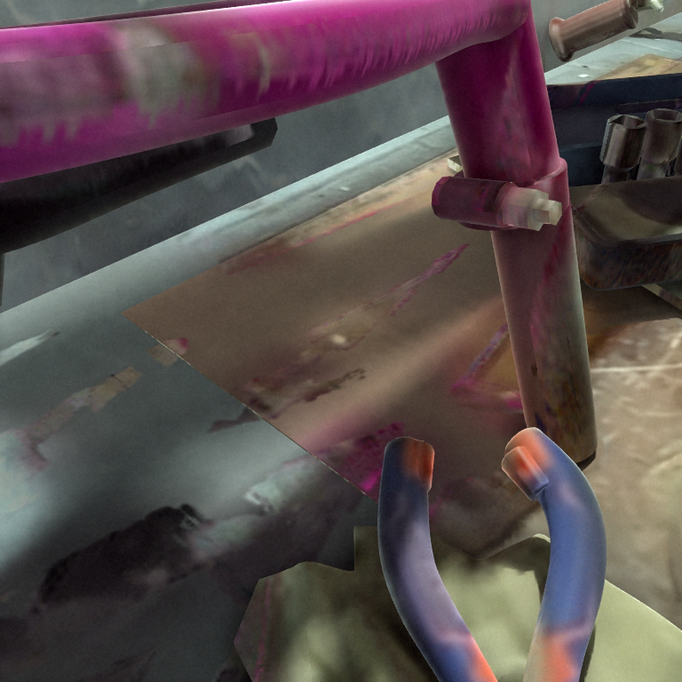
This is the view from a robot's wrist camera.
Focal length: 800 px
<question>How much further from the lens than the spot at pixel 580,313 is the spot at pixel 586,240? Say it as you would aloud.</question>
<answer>ninety-three millimetres</answer>
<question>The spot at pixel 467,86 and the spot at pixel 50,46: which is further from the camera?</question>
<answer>the spot at pixel 467,86</answer>
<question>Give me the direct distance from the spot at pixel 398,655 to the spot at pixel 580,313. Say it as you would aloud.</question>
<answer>one hundred twenty-three millimetres</answer>
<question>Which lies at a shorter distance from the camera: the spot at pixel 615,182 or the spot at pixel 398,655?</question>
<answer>the spot at pixel 398,655</answer>
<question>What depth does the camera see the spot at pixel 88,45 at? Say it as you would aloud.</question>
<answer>eighty-six millimetres</answer>
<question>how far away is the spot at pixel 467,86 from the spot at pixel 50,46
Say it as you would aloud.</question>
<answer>one hundred fifty-three millimetres</answer>
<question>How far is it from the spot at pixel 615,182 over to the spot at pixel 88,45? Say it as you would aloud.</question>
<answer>three hundred seventy-five millimetres</answer>
